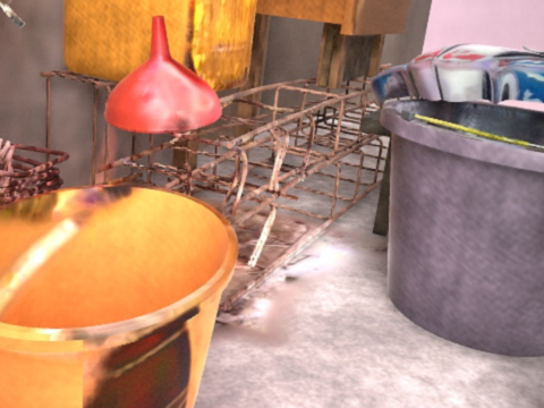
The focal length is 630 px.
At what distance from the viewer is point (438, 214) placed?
721mm

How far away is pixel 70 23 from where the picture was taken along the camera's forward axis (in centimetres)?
93.3

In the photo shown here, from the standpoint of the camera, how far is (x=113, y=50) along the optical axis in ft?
2.970

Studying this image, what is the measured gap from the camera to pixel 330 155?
108.3cm

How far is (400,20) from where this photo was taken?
4.386 ft

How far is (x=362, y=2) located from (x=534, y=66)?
32.4 centimetres

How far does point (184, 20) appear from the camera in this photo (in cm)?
84.3

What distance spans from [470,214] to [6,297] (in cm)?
47.9

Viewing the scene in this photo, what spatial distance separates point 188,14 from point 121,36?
0.118 m

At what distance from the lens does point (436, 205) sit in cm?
71.9

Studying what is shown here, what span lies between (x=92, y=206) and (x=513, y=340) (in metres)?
0.502

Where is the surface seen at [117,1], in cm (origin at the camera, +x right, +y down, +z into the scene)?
(-22.1, -28.8, 88.2)

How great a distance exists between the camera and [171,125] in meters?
0.742

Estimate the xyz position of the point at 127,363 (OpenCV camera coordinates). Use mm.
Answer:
(-91, 100, 388)

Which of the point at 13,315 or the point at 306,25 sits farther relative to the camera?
the point at 306,25

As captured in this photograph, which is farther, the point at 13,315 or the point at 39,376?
the point at 13,315

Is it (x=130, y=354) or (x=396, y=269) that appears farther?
(x=396, y=269)
